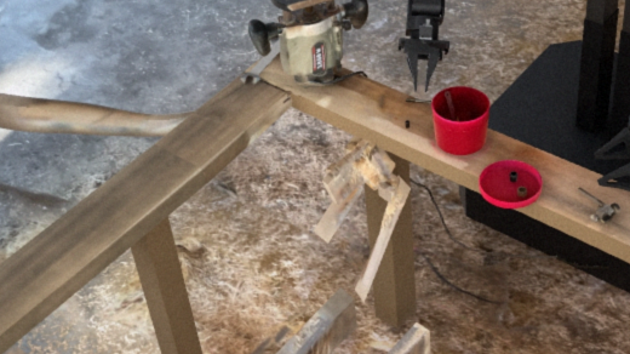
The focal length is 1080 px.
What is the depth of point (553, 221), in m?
2.067
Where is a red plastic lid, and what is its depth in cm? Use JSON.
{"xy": [493, 175], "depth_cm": 214.0}
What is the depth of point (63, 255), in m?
2.125
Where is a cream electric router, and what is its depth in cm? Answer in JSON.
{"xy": [316, 44], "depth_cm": 234.7}
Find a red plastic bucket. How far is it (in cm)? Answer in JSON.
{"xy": [456, 132], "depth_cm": 215.0}
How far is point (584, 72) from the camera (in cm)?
273.1
